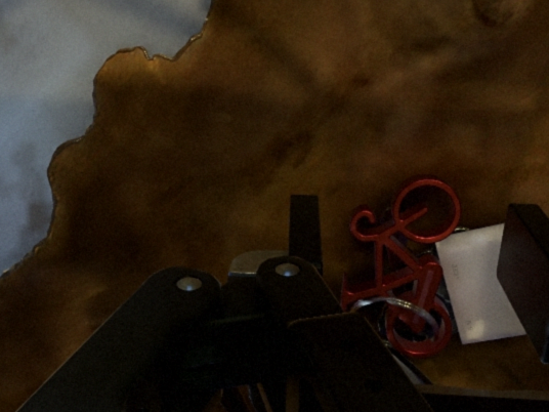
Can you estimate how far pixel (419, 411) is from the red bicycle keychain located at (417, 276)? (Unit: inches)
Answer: My estimate is 4.5 in.
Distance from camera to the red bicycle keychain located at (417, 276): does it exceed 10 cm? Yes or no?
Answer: yes
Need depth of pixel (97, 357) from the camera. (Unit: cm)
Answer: Its depth is about 9.6 cm.
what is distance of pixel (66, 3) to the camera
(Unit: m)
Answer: Estimated at 0.185 m.
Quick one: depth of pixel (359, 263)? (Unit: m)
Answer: Roughly 0.207 m from the viewpoint.
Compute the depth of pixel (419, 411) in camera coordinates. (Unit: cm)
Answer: The camera is 8.2 cm from pixel (419, 411).
